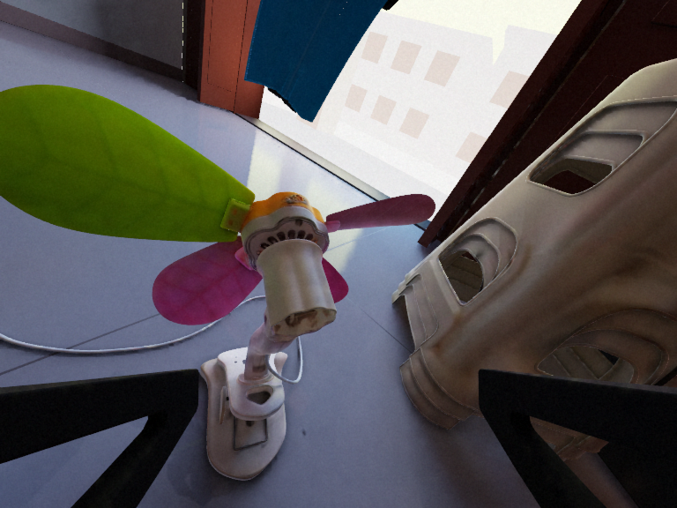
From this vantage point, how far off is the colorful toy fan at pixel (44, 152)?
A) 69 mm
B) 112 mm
B
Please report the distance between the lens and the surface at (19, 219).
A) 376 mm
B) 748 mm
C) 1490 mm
A
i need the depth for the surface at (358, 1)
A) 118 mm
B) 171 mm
A
